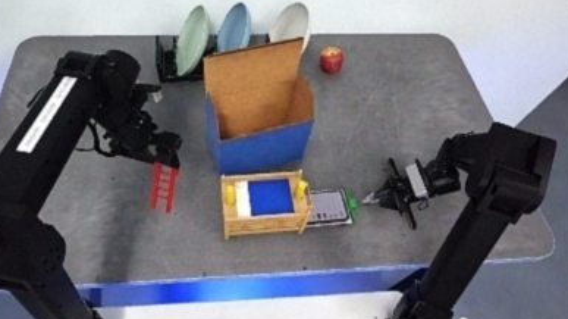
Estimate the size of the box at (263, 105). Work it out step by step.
Physical span ≈ 23.6 cm
Edge pixels: (206, 115), (313, 98)
Span in pixels = √((313 - 206)² + (115 - 98)²) = 108 px
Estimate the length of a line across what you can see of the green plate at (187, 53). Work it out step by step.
Physical span ≈ 19.4 cm
Edge pixels: (181, 76), (203, 7)
Span in pixels = √((203 - 181)² + (76 - 7)²) = 72 px
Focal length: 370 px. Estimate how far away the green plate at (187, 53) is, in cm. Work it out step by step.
Distance from the camera = focal length · physical span / span in pixels = 370 · 19.4 / 72 = 99.7 cm
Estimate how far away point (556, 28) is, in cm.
127.6
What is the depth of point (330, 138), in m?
1.001
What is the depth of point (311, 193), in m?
0.881
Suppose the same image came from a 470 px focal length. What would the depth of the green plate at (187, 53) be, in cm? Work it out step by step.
Distance from the camera = focal length · physical span / span in pixels = 470 · 19.4 / 72 = 126.6 cm
